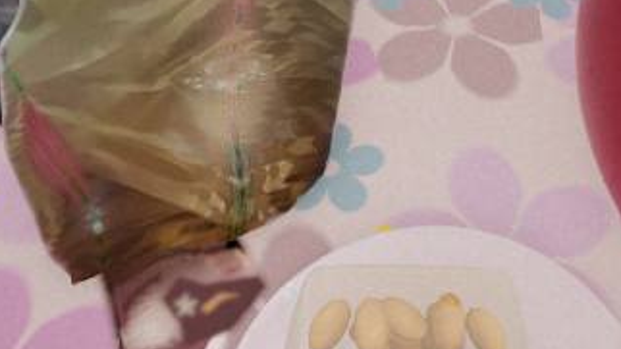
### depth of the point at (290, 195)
19.4 cm

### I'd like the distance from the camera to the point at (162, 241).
19.3 cm

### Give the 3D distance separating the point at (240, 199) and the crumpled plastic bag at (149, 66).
5.3 cm

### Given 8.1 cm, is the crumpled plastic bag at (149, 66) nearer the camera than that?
No

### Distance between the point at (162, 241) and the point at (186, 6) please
9.0 cm

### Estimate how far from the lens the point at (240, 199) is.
17.8 cm

